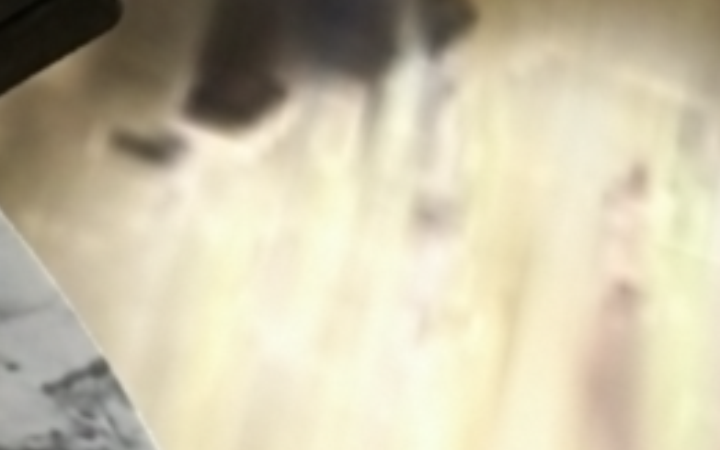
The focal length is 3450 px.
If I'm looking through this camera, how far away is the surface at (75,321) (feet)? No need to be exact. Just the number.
3
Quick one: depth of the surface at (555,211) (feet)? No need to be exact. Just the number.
8
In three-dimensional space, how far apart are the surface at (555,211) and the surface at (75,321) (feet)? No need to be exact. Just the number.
4
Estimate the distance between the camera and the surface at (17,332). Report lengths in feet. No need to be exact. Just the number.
3
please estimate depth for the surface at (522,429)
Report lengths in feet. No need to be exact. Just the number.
7
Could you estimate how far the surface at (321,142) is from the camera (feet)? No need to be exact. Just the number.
8
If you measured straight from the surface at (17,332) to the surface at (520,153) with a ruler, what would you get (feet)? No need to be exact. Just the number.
4
